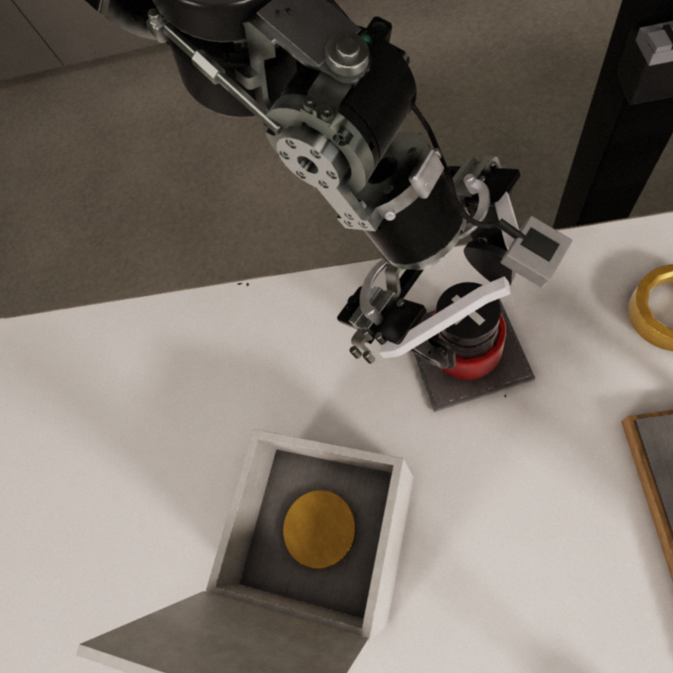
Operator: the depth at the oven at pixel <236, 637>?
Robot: Approximately 10.9 inches.
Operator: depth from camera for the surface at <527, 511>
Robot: Roughly 16.0 inches from the viewpoint.
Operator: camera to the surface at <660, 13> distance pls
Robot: Approximately 14.5 inches.
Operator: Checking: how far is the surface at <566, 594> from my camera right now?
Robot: It's about 14.9 inches away.
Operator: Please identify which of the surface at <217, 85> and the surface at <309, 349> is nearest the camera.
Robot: The closer one is the surface at <217, 85>.
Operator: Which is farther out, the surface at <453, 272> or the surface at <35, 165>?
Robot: The surface at <35, 165> is the more distant one.
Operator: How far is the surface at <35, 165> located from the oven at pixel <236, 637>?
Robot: Somewhere around 77.0 inches.
